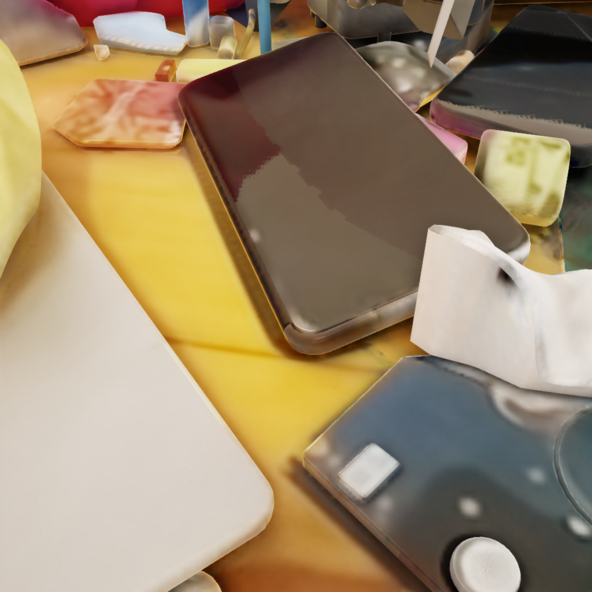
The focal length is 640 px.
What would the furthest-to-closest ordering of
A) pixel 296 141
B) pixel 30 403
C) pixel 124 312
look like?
pixel 296 141, pixel 124 312, pixel 30 403

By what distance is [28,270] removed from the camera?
0.187 meters

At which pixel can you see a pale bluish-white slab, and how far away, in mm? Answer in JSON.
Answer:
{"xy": [151, 25], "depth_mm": 338}

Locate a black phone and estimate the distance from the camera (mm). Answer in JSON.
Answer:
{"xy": [328, 189], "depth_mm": 224}

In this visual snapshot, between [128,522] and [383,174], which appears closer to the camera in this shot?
[128,522]

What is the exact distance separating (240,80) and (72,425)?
185 mm

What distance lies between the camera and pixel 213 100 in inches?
10.82

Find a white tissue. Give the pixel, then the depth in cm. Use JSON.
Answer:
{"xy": [509, 304], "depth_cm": 15.6}

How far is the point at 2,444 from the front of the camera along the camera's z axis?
0.470ft

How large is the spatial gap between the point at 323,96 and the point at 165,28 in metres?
0.127

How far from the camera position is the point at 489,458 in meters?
0.159

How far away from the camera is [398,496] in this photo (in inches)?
6.03

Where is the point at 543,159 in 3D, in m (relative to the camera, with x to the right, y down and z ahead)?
(0.084, -0.046, 0.217)

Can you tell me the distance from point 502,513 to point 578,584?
2.1cm

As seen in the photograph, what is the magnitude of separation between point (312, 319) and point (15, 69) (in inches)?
4.52

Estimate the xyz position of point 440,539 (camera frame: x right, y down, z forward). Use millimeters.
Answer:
(33, 55, 145)

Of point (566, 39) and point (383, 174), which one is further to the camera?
point (566, 39)

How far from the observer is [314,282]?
199mm

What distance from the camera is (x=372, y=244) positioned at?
0.203 m

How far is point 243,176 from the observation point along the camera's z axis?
0.238 meters
